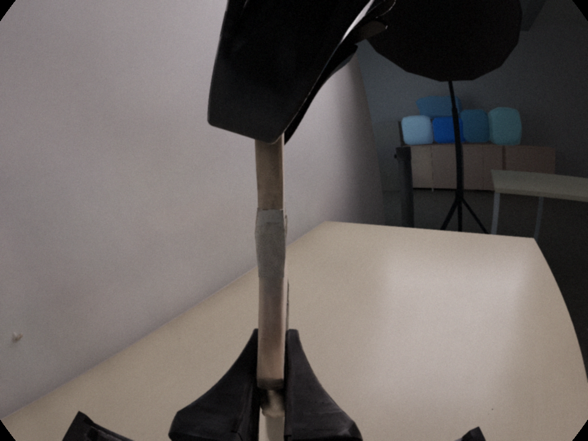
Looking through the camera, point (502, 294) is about 31.2 cm away.
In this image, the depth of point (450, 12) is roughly 66.2 cm.
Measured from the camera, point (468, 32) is 68.1 cm away.
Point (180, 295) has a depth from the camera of 44.5 cm.
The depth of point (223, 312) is 44.4 cm.
